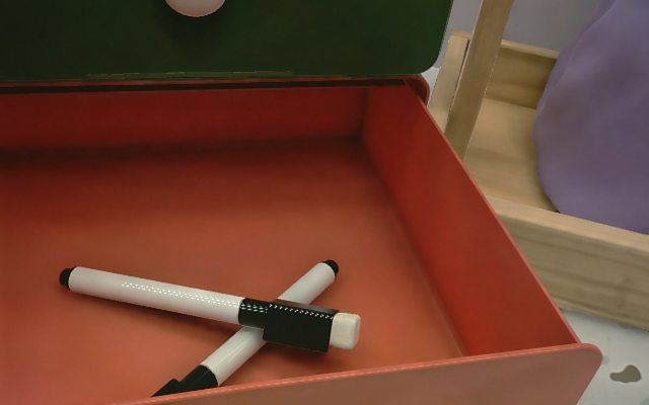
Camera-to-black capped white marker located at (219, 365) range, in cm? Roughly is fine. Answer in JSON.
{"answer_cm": 21}

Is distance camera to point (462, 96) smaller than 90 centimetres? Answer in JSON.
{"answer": true}

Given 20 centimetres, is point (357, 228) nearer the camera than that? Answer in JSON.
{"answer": false}

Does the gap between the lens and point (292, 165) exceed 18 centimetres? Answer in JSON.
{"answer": true}

